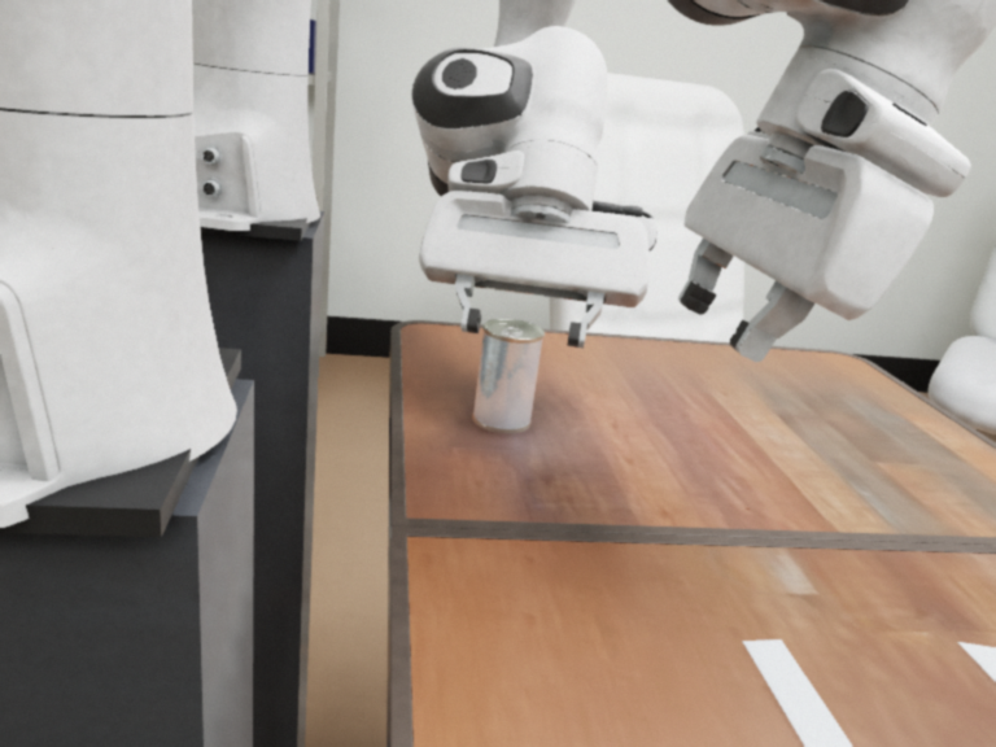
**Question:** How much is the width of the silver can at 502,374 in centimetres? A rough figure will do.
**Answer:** 5 centimetres.

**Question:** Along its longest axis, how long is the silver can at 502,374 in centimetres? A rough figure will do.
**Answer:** 10 centimetres.

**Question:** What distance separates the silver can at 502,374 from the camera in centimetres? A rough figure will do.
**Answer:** 67 centimetres.

